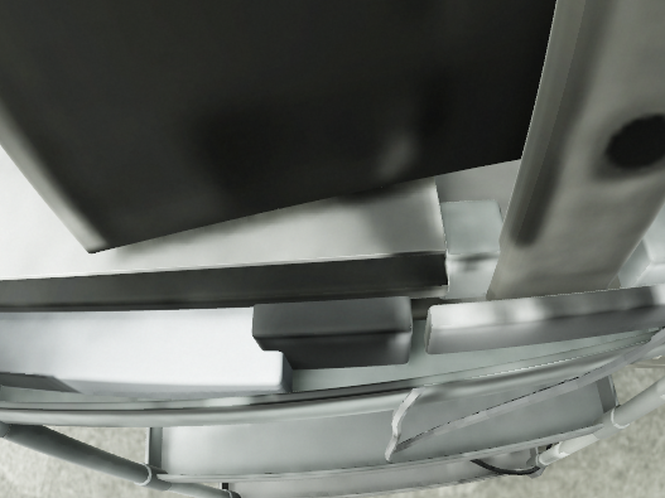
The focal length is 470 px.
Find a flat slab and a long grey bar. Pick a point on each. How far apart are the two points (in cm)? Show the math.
Flat slab: at (398, 279), depth ~ 25.3 cm
Long grey bar: at (635, 308), depth ~ 24.5 cm
Gap across the image ~ 15.0 cm
Depth gap = 25.3 - 24.5 = 0.8 cm
Total distance = sqrt(gap across the image**2 + depth gap**2) = sqrt(15.0**2 + 0.8**2) = 15.0 cm
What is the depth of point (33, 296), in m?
0.28
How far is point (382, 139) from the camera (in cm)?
23.2
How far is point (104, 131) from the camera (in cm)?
19.2
